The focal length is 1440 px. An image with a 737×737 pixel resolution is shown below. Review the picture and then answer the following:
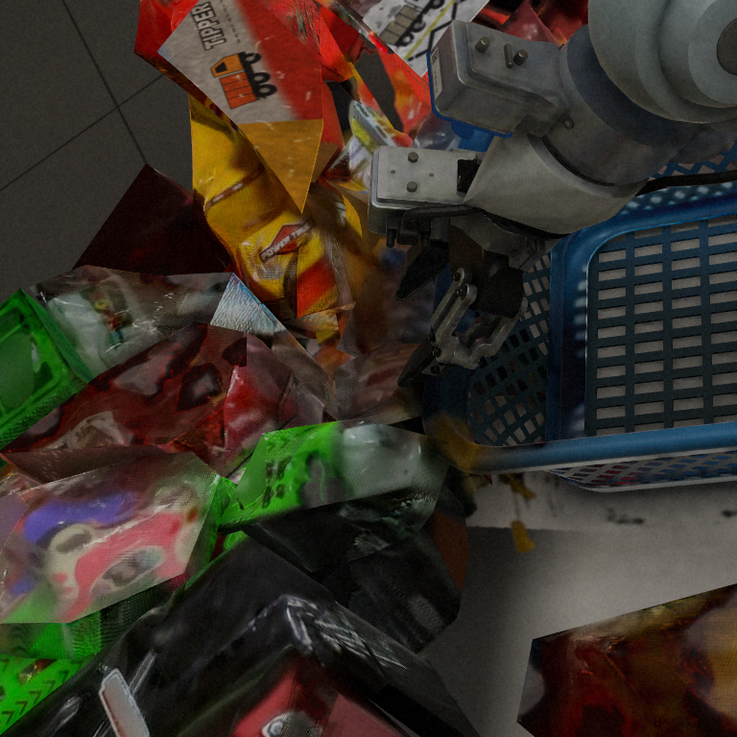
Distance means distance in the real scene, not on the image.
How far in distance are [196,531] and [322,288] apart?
0.890ft

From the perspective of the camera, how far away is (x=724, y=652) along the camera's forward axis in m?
0.777

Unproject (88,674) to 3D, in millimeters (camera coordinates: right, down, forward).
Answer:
(-164, 179, 840)

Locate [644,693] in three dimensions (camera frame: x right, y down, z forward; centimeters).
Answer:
(15.2, 17.9, 78.9)

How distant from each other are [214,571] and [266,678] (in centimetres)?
7.5

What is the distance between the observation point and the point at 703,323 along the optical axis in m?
1.013

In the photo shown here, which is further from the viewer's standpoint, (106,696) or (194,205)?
(194,205)

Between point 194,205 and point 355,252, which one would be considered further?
point 194,205

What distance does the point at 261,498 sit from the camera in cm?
88.0

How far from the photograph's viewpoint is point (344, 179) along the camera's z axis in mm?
993

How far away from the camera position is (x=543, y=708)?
0.839 m

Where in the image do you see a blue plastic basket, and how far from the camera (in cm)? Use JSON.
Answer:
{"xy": [562, 452], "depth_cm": 83.9}

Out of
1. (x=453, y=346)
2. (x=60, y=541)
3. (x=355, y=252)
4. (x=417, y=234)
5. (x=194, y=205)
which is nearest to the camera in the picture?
(x=417, y=234)

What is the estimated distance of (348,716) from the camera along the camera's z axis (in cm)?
73.4

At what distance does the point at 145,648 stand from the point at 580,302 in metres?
0.424

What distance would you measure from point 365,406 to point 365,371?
0.027 metres

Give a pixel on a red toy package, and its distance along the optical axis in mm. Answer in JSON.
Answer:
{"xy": [239, 47], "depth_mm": 884}

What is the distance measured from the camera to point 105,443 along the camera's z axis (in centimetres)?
88.4

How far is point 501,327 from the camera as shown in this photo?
78.3cm
